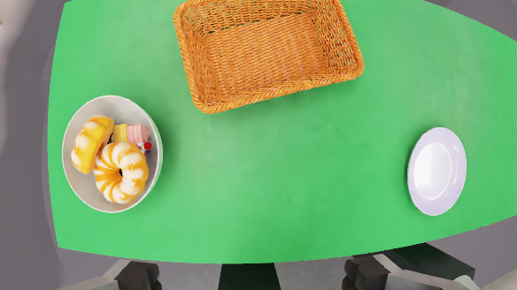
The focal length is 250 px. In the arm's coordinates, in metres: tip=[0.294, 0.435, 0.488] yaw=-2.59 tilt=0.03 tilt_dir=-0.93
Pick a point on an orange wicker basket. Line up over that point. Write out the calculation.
Orange wicker basket: at (277, 61)
Spot straight below the gripper: (244, 173)
Offset right in the picture ≈ 0.066 m
Offset up in the picture ≈ 0.216 m
Picture right, in the arm's axes = (cos(yaw), sin(yaw)) = (cos(-2.59), sin(-2.59)) = (-0.852, -0.524)
Picture up, in the arm's axes = (-sin(yaw), cos(yaw)) = (0.524, -0.852)
Move = offset right × picture right + offset up × picture up = 0.066 × (-0.852, -0.524) + 0.216 × (0.524, -0.852) = (0.057, -0.219) m
New position = tip + move = (0.294, 0.435) + (0.057, -0.219) = (0.351, 0.216) m
Distance to move = √(0.057² + (-0.219)²) = 0.226 m
Lined up before moving (within 0.02 m)? 0.226 ≥ 0.02, so no
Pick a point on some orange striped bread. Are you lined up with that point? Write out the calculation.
Orange striped bread: at (128, 187)
Spot straight below the gripper: (244, 173)
Offset right in the picture ≈ -0.188 m
Offset up in the picture ≈ -0.015 m
Picture right, in the arm's axes = (cos(yaw), sin(yaw)) = (cos(-2.59), sin(-2.59)) = (-0.852, -0.524)
Picture up, in the arm's axes = (-sin(yaw), cos(yaw)) = (0.524, -0.852)
Move = offset right × picture right + offset up × picture up = -0.188 × (-0.852, -0.524) + (-0.015) × (0.524, -0.852) = (0.152, 0.111) m
New position = tip + move = (0.294, 0.435) + (0.152, 0.111) = (0.446, 0.546) m
Distance to move = √(0.152² + 0.111²) = 0.188 m
Lined up (within 0.02 m)? 0.188 ≥ 0.02, so no
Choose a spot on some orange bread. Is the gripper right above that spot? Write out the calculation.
Orange bread: at (99, 126)
Spot straight below the gripper: (244, 173)
Offset right in the picture ≈ -0.238 m
Offset up in the picture ≈ 0.086 m
Picture right, in the arm's axes = (cos(yaw), sin(yaw)) = (cos(-2.59), sin(-2.59)) = (-0.852, -0.524)
Picture up, in the arm's axes = (-sin(yaw), cos(yaw)) = (0.524, -0.852)
Move = offset right × picture right + offset up × picture up = -0.238 × (-0.852, -0.524) + 0.086 × (0.524, -0.852) = (0.248, 0.051) m
New position = tip + move = (0.294, 0.435) + (0.248, 0.051) = (0.542, 0.486) m
Distance to move = √(0.248² + 0.051²) = 0.253 m
Lined up (within 0.02 m)? 0.253 ≥ 0.02, so no
